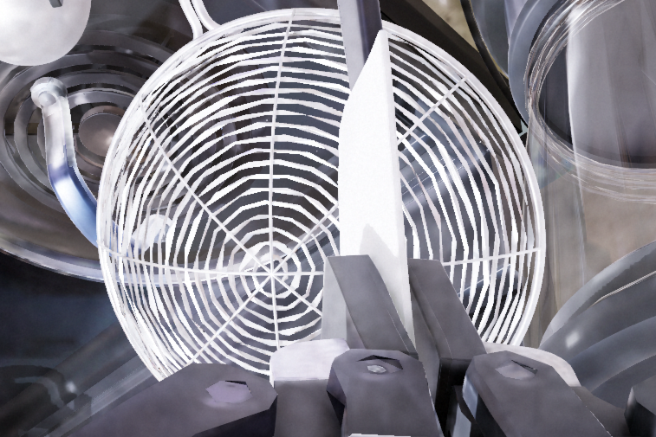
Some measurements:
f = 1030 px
Fingertips to the wire mesh strainer seen at (133,118): how far? In cm, please. A rough figure will do. Say it as you would aloud.
=> Twenty centimetres
